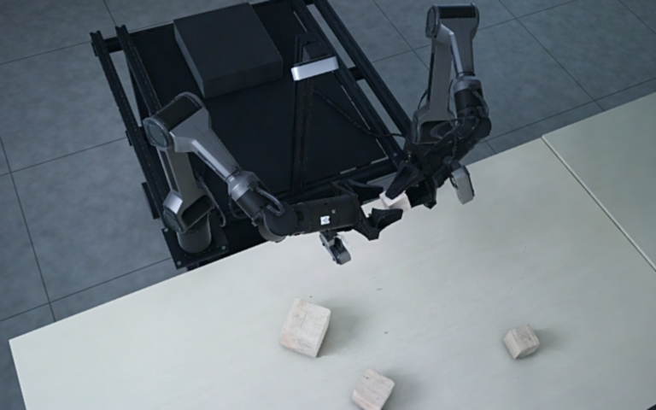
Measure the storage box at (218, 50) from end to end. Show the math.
Physical size ≈ 24.1 cm
Edges: (186, 60), (269, 37)
Size in the image = sqrt((269 - 186)^2 + (60 - 37)^2) = 86 px
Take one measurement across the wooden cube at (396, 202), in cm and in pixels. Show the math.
Physical size ≈ 5.2 cm
Edges: (381, 201), (409, 203)
Size in the image = sqrt((409 - 381)^2 + (203 - 201)^2) = 28 px
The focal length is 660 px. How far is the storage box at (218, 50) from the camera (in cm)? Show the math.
Depth = focal length * physical size / size in the image = 660 * 24.1 / 86 = 185.0 cm
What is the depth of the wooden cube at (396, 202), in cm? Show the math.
Depth = focal length * physical size / size in the image = 660 * 5.2 / 28 = 122.6 cm
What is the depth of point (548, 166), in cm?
173.5
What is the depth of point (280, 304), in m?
1.449
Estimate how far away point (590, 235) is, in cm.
161.8
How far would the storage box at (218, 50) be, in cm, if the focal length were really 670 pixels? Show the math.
Depth = focal length * physical size / size in the image = 670 * 24.1 / 86 = 187.8 cm
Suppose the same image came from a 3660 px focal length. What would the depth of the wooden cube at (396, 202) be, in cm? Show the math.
Depth = focal length * physical size / size in the image = 3660 * 5.2 / 28 = 679.7 cm
